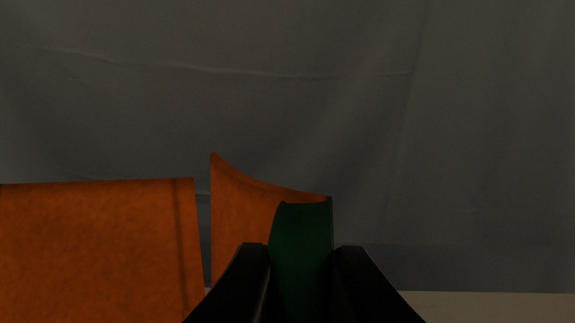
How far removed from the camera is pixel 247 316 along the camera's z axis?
88mm

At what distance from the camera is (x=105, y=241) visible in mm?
208

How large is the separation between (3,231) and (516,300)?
757mm

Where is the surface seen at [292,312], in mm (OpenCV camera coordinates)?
(1, 27, 108)

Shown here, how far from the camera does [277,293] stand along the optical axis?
0.357 ft

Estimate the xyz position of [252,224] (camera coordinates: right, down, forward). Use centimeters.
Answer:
(-0.9, 1.7, 15.7)

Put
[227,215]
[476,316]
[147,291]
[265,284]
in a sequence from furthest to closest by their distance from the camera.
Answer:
1. [476,316]
2. [147,291]
3. [227,215]
4. [265,284]

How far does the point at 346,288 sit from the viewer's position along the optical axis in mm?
99

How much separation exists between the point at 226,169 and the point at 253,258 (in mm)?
71

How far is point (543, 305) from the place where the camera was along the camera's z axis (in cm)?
82.3

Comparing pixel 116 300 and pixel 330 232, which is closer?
pixel 330 232

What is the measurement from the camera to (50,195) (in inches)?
8.74

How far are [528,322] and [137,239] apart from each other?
724mm

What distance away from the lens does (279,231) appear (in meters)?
0.11

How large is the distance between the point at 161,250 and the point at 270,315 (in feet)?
0.32

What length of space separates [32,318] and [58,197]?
0.04 metres

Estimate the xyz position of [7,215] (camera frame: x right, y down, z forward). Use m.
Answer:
(-0.105, 0.020, 0.226)

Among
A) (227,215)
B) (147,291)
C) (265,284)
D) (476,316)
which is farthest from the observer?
(476,316)

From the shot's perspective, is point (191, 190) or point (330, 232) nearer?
point (330, 232)

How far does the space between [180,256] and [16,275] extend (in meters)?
0.07

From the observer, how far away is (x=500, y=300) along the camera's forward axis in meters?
0.83

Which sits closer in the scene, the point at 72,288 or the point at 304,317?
the point at 304,317

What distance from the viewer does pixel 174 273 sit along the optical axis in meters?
0.20
